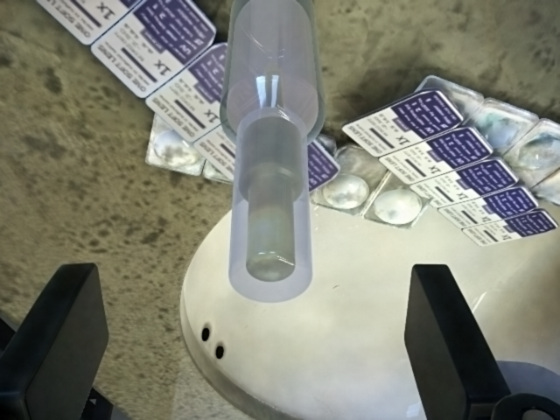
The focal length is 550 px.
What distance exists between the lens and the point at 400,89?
244 millimetres

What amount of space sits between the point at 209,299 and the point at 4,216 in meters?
0.201

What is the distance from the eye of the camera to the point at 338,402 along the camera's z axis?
58.5 centimetres

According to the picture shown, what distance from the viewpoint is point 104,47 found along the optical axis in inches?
8.61

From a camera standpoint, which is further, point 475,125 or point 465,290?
point 465,290

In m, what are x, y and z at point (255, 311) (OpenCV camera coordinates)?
(-0.024, 0.098, 0.526)

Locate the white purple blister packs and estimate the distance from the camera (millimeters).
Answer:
(454, 164), 257 millimeters

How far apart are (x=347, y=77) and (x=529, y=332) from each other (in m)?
0.433

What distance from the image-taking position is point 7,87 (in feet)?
0.798

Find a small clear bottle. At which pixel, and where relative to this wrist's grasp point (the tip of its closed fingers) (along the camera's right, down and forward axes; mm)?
[264,68], offset (1, -58, 37)

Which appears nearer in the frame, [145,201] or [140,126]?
[140,126]

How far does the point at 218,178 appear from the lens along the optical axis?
28.1 cm

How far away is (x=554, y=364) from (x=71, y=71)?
505mm

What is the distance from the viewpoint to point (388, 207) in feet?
0.932

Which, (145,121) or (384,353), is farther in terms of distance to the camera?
(384,353)

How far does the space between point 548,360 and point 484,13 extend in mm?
429

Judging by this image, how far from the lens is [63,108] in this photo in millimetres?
252

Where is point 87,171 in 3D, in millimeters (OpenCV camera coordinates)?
(-99, -20, 281)

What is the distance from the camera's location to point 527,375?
87mm
